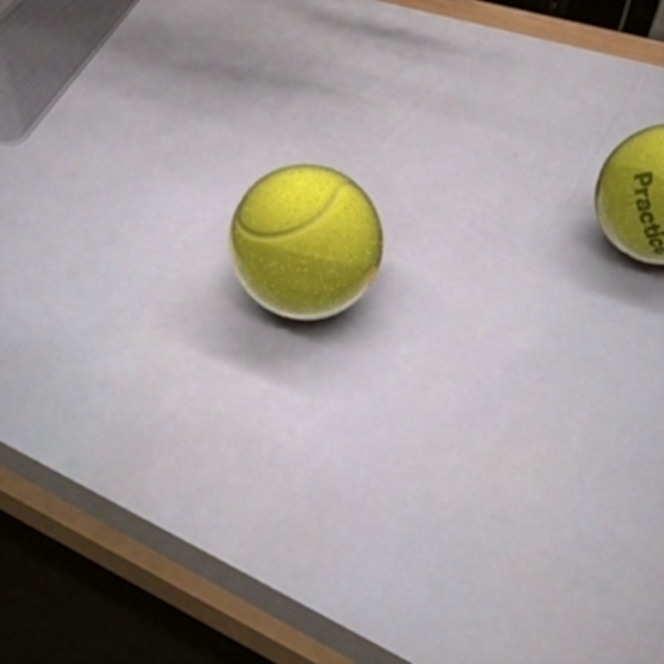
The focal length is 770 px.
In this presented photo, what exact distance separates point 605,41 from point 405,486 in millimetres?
510

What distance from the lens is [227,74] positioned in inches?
20.84

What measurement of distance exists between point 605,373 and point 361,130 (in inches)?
8.98

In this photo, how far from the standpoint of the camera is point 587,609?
0.832ft

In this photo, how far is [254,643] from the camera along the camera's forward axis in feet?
0.895

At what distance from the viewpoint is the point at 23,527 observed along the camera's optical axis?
0.472m

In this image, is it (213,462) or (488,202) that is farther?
(488,202)

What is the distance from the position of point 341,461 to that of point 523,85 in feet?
1.158

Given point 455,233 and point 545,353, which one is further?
point 455,233

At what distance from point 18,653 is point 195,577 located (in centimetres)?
20.2

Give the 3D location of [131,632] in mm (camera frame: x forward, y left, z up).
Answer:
(426, 111, -167)

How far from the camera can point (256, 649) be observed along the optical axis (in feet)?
0.904

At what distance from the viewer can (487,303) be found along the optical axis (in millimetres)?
365

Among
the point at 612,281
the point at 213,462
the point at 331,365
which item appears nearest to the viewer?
the point at 213,462

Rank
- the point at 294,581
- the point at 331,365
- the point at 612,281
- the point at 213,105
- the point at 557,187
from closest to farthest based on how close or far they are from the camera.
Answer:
the point at 294,581 → the point at 331,365 → the point at 612,281 → the point at 557,187 → the point at 213,105

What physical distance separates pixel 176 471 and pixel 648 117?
39.8 cm

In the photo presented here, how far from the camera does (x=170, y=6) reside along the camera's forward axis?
611 mm

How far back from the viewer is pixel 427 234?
1.324 ft

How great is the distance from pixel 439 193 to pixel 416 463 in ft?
0.627

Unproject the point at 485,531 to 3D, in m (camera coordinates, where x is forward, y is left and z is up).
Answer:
(0.274, -0.055, -0.071)

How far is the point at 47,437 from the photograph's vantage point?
296mm

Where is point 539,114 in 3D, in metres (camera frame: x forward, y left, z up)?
(0.505, -0.137, 0.143)

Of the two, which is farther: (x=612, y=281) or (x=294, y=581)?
(x=612, y=281)
